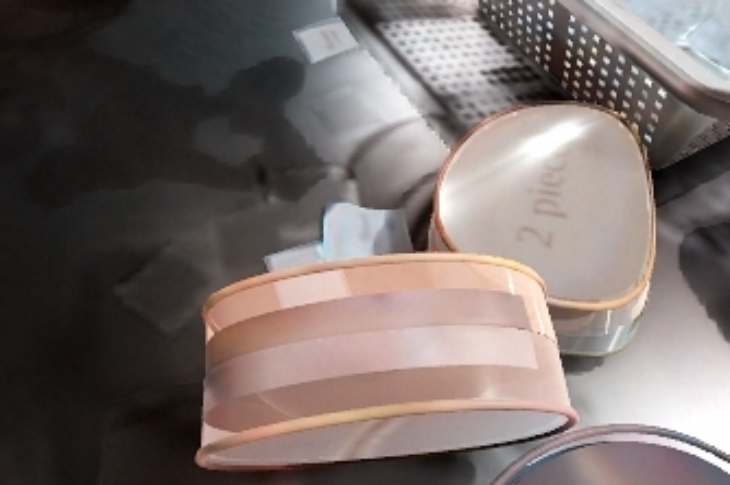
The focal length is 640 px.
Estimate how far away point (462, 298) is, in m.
0.26
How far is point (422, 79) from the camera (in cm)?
53.5
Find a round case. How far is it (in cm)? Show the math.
Location: (357, 344)
Endpoints: (205, 373), (556, 342)
Size in the image = √((556 - 205)² + (373 - 342)²) = 352 px
True size ≈ 14.9 cm
Depth = focal length · true size / size in the image = 640 · 14.9 / 352 = 27.1 cm
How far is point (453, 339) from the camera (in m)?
0.25
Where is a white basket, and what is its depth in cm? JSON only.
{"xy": [582, 14], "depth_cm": 41.3}
